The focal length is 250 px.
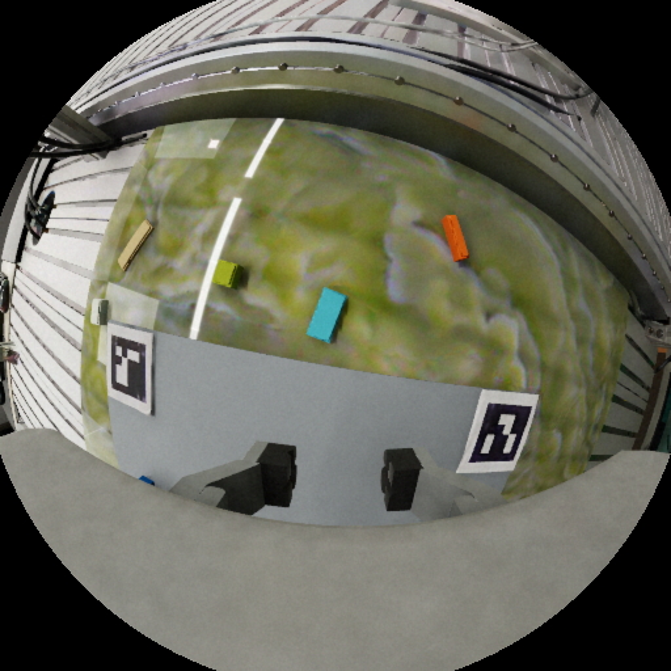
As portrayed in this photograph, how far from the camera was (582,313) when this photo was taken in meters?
0.150

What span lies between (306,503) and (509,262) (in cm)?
24.6

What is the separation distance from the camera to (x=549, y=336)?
0.498 ft

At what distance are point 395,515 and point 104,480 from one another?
0.662 ft

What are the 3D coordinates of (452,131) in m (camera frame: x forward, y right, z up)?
(0.116, 0.083, 0.144)

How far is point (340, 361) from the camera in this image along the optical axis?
0.156 m

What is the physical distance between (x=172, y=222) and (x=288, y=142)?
11.4cm

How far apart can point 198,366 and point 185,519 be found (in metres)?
0.150

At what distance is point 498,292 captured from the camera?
15.2 centimetres

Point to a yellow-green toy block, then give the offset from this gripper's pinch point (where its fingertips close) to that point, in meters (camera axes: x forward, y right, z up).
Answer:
(223, 271), offset (0.060, -0.074, 0.089)

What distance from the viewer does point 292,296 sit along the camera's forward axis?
155mm

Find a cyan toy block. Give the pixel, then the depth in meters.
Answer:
(328, 302), 0.149 meters

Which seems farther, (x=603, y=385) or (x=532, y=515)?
(x=603, y=385)

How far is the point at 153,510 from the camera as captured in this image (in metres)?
0.026

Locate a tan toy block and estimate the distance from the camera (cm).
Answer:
(130, 248), 15.0 cm

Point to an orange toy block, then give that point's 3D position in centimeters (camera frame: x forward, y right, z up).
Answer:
(451,232), at (14.2, 7.8, 6.9)

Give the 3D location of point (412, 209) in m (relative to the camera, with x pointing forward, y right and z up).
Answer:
(0.150, 0.054, 0.088)

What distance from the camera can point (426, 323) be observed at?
0.154m

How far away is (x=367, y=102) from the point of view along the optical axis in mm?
115

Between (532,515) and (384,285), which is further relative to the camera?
(384,285)
